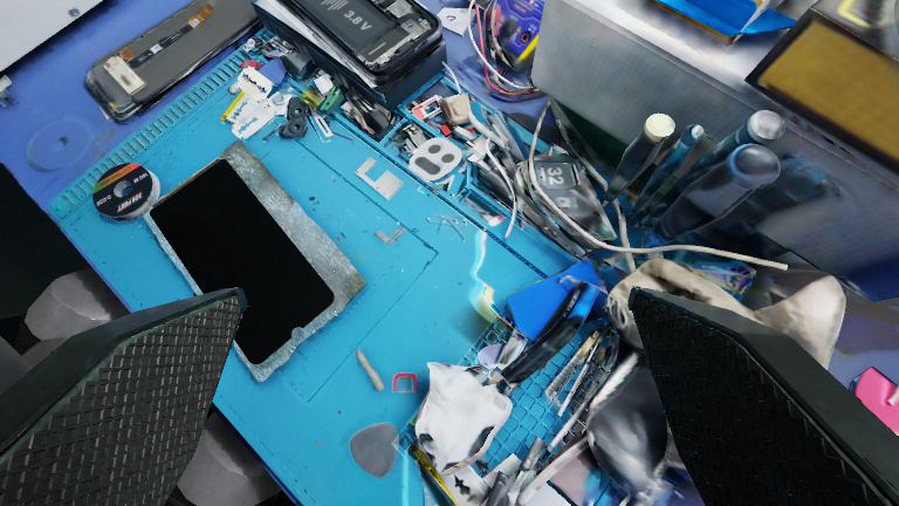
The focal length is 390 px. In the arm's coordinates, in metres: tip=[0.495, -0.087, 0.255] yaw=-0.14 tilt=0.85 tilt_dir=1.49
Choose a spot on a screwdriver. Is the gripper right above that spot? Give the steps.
Screwdriver: at (685, 213)
Spot straight below the gripper: (461, 353)
Error right in the picture: about 0.117 m
Error up in the picture: about 0.062 m
Picture right, in the arm's axes = (cos(yaw), sin(yaw)) = (cos(-0.14), sin(-0.14)) = (0.990, -0.140)
Picture up, in the arm's axes = (-sin(yaw), cos(yaw)) = (0.140, 0.990)
Move = error right * picture right + error up * picture up = 0.117 * (0.990, -0.140) + 0.062 * (0.140, 0.990) = (0.125, 0.045) m
Target = tip + move = (0.495, -0.087) + (0.125, 0.045) = (0.620, -0.042) m
Length of the move = sqrt(0.125^2 + 0.045^2) = 0.133 m
Lined up (within 0.02 m)? 0.133 >= 0.02, so no
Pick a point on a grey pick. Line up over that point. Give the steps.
Grey pick: at (372, 451)
Spot straight below the gripper: (461, 353)
Error right in the picture: about -0.059 m
Error up in the picture: about -0.063 m
Picture right, in the arm's axes = (cos(yaw), sin(yaw)) = (cos(-0.14), sin(-0.14)) = (0.990, -0.140)
Picture up, in the arm's axes = (-sin(yaw), cos(yaw)) = (0.140, 0.990)
Move = error right * picture right + error up * picture up = -0.059 * (0.990, -0.140) + (-0.063) * (0.140, 0.990) = (-0.067, -0.054) m
Target = tip + move = (0.495, -0.087) + (-0.067, -0.054) = (0.428, -0.141) m
Length of the move = sqrt((-0.067)^2 + (-0.054)^2) = 0.086 m
Already lined up (within 0.02 m)? 0.086 >= 0.02, so no
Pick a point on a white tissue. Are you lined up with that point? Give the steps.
White tissue: at (464, 423)
Spot straight below the gripper: (461, 353)
Error right in the picture: about 0.003 m
Error up in the picture: about -0.043 m
Picture right, in the arm's axes = (cos(yaw), sin(yaw)) = (cos(-0.14), sin(-0.14)) = (0.990, -0.140)
Picture up, in the arm's axes = (-sin(yaw), cos(yaw)) = (0.140, 0.990)
Move = error right * picture right + error up * picture up = 0.003 * (0.990, -0.140) + (-0.043) * (0.140, 0.990) = (-0.003, -0.043) m
Target = tip + move = (0.495, -0.087) + (-0.003, -0.043) = (0.492, -0.130) m
Length of the move = sqrt((-0.003)^2 + (-0.043)^2) = 0.043 m
Lined up (within 0.02 m)? 0.043 >= 0.02, so no
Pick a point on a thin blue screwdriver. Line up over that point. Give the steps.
Thin blue screwdriver: at (681, 152)
Spot straight below the gripper: (461, 353)
Error right in the picture: about 0.120 m
Error up in the picture: about 0.095 m
Picture right, in the arm's axes = (cos(yaw), sin(yaw)) = (cos(-0.14), sin(-0.14)) = (0.990, -0.140)
Picture up, in the arm's axes = (-sin(yaw), cos(yaw)) = (0.140, 0.990)
Move = error right * picture right + error up * picture up = 0.120 * (0.990, -0.140) + 0.095 * (0.140, 0.990) = (0.132, 0.077) m
Target = tip + move = (0.495, -0.087) + (0.132, 0.077) = (0.627, -0.010) m
Length of the move = sqrt(0.132^2 + 0.077^2) = 0.153 m
Already lined up (within 0.02 m)? 0.153 >= 0.02, so no
